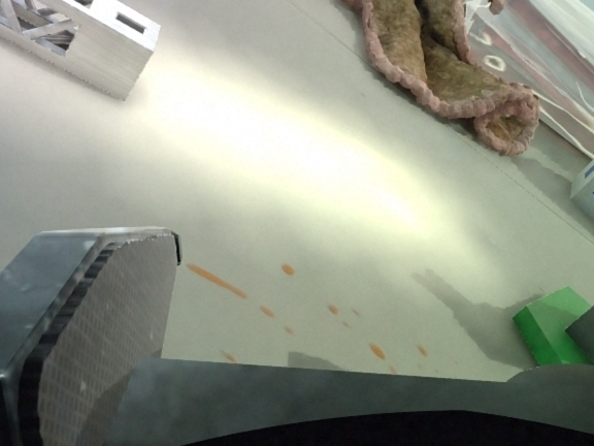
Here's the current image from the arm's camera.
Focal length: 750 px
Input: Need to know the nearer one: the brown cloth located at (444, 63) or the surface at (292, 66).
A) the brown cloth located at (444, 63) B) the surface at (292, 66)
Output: B) the surface at (292, 66)
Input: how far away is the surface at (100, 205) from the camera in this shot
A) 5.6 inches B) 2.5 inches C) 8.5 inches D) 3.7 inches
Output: C) 8.5 inches
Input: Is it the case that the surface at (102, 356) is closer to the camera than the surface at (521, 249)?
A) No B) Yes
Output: B) Yes
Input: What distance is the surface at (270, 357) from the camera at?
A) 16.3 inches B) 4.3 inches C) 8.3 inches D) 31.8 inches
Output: C) 8.3 inches
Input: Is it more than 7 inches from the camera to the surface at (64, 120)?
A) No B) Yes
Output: B) Yes
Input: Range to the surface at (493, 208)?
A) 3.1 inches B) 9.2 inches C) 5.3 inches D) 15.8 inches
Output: D) 15.8 inches
